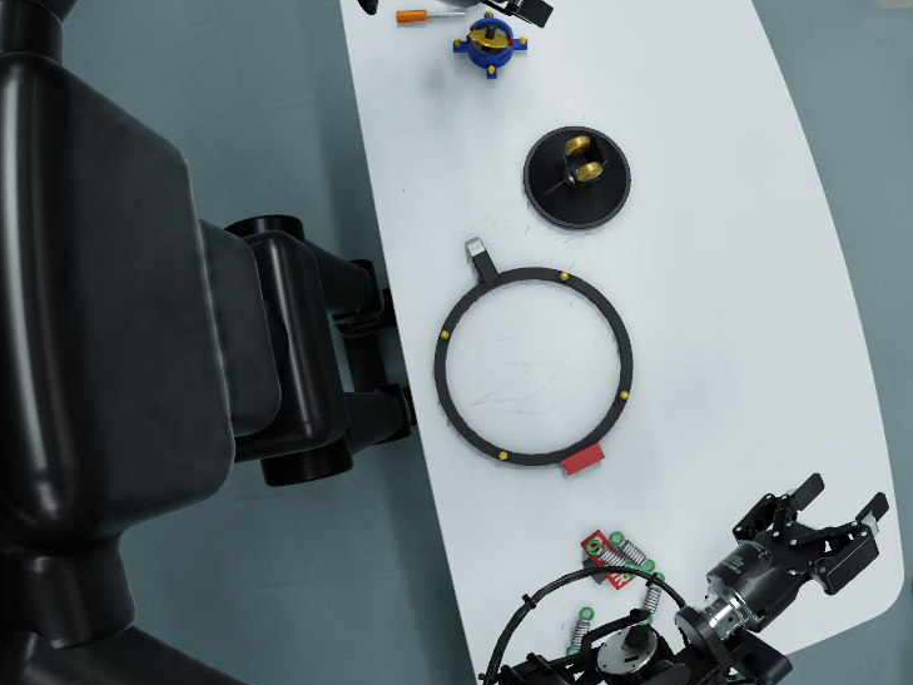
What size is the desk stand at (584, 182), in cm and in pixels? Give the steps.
Actual size ≈ 13.1 cm
Edges: (528, 154), (624, 202)
Size in the image = √((624 - 528)² + (202 - 154)²) = 107 px
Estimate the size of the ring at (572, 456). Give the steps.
Actual size ≈ 22.8 cm
Edges: (439, 334), (631, 388)
Size in the image = √((631 - 439)² + (388 - 334)²) = 199 px
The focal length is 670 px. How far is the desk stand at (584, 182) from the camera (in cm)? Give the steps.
Depth = focal length · actual size / size in the image = 670 · 13.1 / 107 = 82.0 cm
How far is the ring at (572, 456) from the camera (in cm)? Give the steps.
Depth = focal length · actual size / size in the image = 670 · 22.8 / 199 = 76.8 cm
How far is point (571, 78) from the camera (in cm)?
83.5
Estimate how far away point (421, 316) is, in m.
0.785
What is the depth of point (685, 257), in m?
0.781
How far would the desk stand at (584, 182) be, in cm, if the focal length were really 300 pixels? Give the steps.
Depth = focal length · actual size / size in the image = 300 · 13.1 / 107 = 36.7 cm
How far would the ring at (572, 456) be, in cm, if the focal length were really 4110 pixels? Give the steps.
Depth = focal length · actual size / size in the image = 4110 · 22.8 / 199 = 470.9 cm
